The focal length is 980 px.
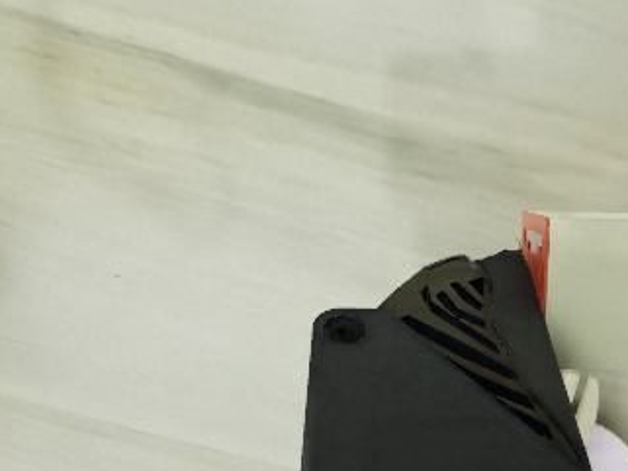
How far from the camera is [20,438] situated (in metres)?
0.37

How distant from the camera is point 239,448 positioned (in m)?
0.36

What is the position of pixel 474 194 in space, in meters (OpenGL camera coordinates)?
(0.054, 0.013, -0.325)

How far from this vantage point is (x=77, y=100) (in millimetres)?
333

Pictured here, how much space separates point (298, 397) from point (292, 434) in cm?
1.6

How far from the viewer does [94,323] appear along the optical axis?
35.5 cm

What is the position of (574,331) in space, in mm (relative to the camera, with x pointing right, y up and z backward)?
(49, -18, -181)

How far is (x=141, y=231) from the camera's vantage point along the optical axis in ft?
1.12

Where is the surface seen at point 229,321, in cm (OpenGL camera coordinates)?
(-2.9, -3.1, -34.9)

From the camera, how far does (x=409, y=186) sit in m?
0.33

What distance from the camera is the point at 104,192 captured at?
0.34 metres

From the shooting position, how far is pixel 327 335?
0.15 metres

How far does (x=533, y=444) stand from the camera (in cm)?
13.1
